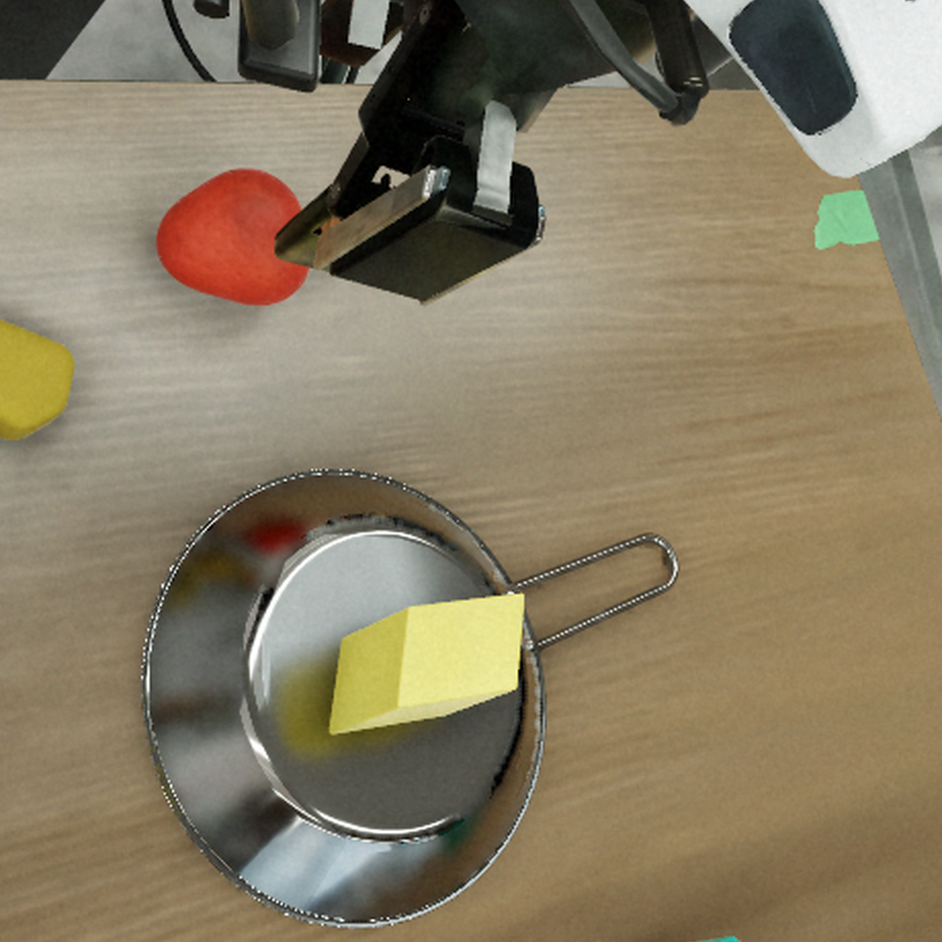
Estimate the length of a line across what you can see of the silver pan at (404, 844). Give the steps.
Actual size ~ 12.8 cm
Opposite edges: (228, 878), (459, 518)
Size in pixels = sqrt((459 - 228)**2 + (878 - 518)**2) = 428 px
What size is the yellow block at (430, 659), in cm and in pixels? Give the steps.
Actual size ~ 5.4 cm
Opposite edges: (336, 676), (519, 645)
Size in pixels = sqrt((519 - 336)**2 + (676 - 645)**2) = 186 px
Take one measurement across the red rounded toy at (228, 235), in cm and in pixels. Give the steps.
Actual size ~ 4.1 cm
Opposite edges: (221, 172), (237, 302)
Size in pixels = sqrt((237 - 221)**2 + (302 - 172)**2) = 131 px
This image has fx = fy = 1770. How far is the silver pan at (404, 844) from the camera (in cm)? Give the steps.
Distance from the camera = focal length * actual size / size in pixels = 1770 * 12.8 / 428 = 52.9 cm
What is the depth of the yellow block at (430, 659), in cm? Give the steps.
Distance from the camera = focal length * actual size / size in pixels = 1770 * 5.4 / 186 = 51.4 cm
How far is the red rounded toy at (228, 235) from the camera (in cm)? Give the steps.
Distance from the camera = focal length * actual size / size in pixels = 1770 * 4.1 / 131 = 55.4 cm
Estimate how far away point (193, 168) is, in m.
0.58
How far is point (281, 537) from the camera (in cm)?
52.6
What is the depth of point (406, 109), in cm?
45.1
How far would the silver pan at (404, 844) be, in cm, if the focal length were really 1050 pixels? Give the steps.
Distance from the camera = focal length * actual size / size in pixels = 1050 * 12.8 / 428 = 31.4 cm
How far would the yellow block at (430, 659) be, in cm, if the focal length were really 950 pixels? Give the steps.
Distance from the camera = focal length * actual size / size in pixels = 950 * 5.4 / 186 = 27.6 cm
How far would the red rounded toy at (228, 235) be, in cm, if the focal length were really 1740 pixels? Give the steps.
Distance from the camera = focal length * actual size / size in pixels = 1740 * 4.1 / 131 = 54.5 cm
